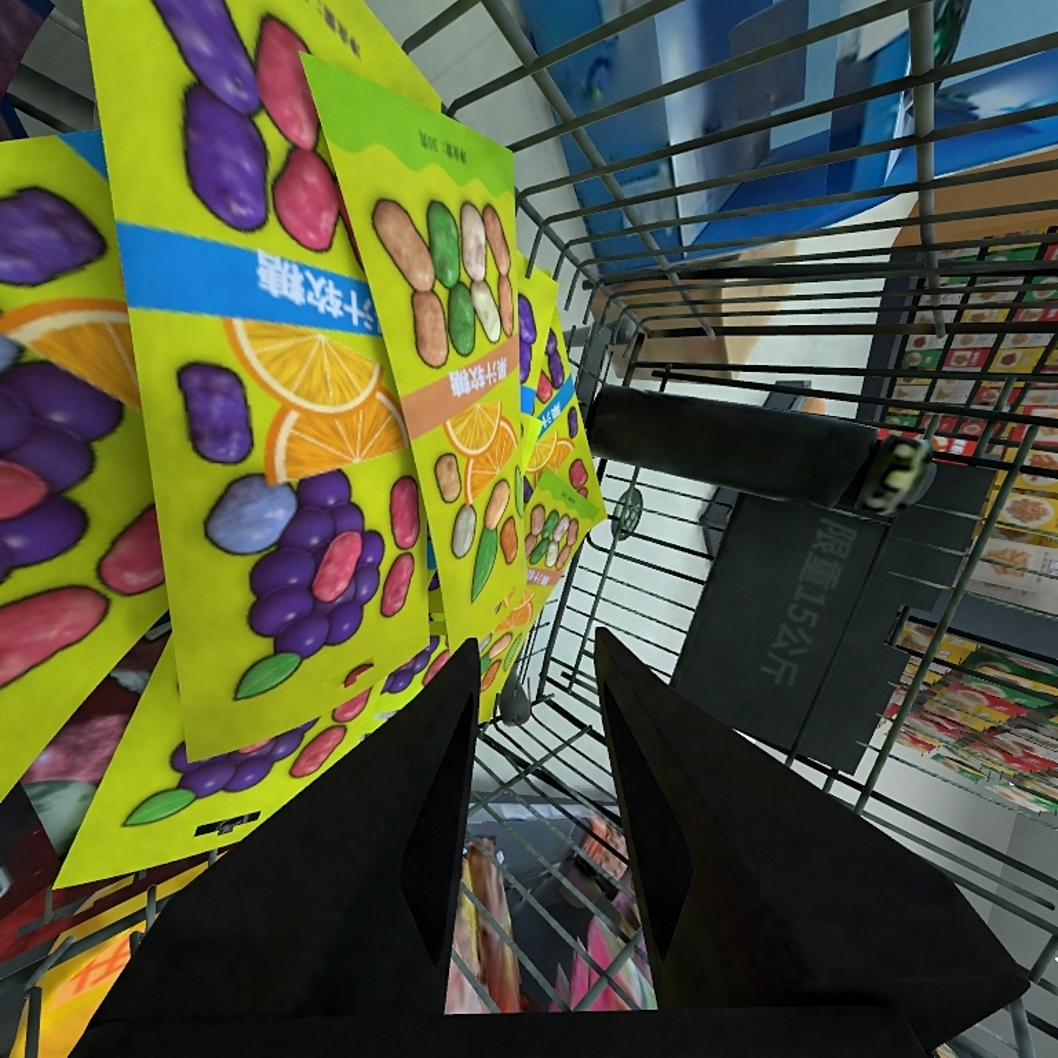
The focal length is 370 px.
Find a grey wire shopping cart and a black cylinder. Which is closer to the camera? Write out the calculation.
Grey wire shopping cart: at (830, 605), depth ~ 30.5 cm
Black cylinder: at (777, 438), depth ~ 26.3 cm
Compare the depths: 26.3 < 30.5
Closer to the camera: black cylinder
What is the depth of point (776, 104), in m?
0.63
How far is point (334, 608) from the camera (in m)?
0.14
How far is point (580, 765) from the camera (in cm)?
168.0
